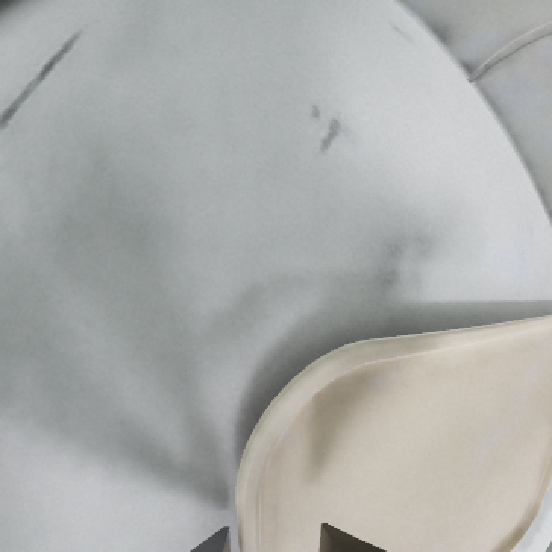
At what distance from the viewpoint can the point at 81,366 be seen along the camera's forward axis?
0.060 metres

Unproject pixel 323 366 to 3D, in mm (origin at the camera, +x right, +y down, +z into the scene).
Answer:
(10, 19, 66)

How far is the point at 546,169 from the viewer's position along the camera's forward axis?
0.143 meters

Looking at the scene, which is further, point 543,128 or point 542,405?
point 542,405

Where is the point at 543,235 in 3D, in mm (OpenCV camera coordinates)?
(178, -34, 164)

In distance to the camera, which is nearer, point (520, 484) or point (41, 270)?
point (41, 270)

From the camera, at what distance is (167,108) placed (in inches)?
2.74

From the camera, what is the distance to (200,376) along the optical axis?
0.233 ft

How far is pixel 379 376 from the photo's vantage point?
8.9cm

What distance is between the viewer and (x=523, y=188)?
0.151 m

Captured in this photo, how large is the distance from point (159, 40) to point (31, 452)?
110 mm

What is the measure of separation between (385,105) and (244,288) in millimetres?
83

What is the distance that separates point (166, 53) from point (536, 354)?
230mm

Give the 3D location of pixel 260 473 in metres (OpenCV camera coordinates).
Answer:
(-0.003, 0.041, 0.059)

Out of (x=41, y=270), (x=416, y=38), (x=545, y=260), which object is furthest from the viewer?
(x=545, y=260)

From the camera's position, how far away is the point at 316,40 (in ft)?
0.293

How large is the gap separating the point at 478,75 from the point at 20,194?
0.202m

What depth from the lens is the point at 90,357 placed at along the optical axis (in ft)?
0.199

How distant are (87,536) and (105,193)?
88 millimetres

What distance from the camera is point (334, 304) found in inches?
3.44

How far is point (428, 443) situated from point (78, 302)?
125 millimetres

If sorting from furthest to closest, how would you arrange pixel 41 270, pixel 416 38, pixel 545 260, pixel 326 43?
1. pixel 545 260
2. pixel 416 38
3. pixel 326 43
4. pixel 41 270

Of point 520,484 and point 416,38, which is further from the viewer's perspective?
point 520,484
